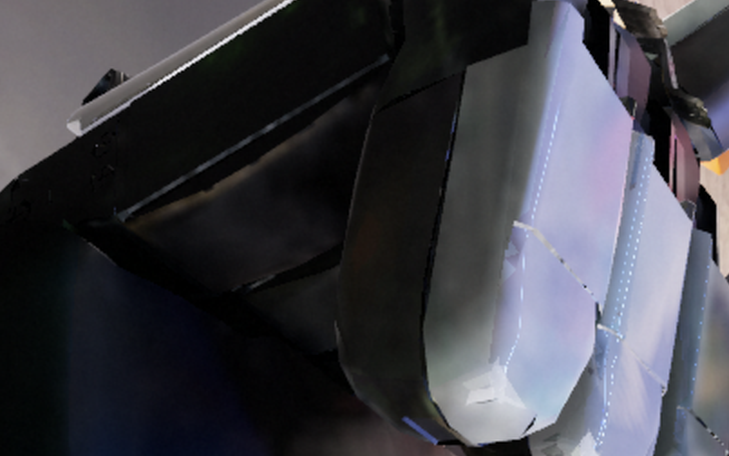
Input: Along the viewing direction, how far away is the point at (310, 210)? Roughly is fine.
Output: The camera is separated from the point at (310, 210) by 10 cm.
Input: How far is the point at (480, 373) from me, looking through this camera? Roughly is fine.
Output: In camera coordinates, the point at (480, 373) has a depth of 6 cm.
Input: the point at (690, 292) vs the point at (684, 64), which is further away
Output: Of the point at (690, 292) and the point at (684, 64), the more remote from the camera is the point at (684, 64).
